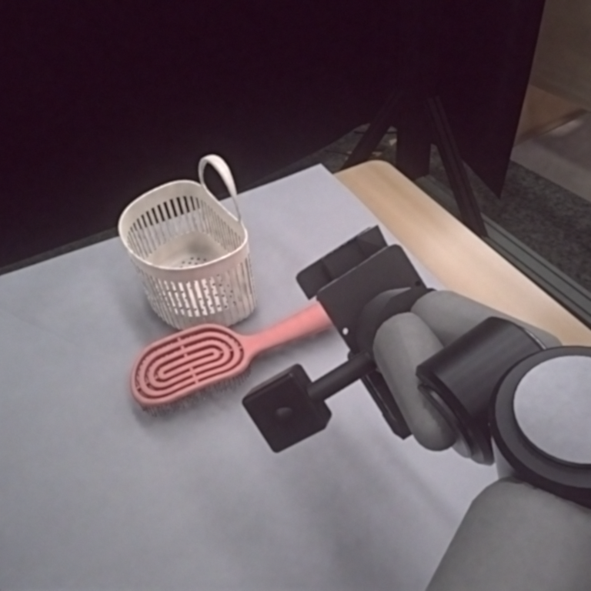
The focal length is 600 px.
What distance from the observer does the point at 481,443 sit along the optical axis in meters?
0.269

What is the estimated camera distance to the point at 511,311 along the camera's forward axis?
0.669 metres

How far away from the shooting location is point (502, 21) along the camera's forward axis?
155.4 cm

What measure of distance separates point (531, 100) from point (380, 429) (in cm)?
177.3

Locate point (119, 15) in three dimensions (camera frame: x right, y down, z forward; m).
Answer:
(-0.430, -0.685, 1.470)

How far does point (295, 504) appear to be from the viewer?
1.664ft

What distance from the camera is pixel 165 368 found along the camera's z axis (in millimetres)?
583

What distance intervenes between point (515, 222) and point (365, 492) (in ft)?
4.863

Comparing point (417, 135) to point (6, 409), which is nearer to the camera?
point (6, 409)

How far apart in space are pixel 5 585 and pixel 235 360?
10.38 inches

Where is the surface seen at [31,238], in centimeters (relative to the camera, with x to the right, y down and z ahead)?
(-77.5, -16.8, 176.4)

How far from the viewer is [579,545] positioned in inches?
7.79

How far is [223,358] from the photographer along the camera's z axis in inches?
23.10

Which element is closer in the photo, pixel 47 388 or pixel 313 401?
pixel 313 401

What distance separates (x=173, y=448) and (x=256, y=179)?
1.512m

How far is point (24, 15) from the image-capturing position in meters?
1.414

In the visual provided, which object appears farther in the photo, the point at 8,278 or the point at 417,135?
the point at 417,135
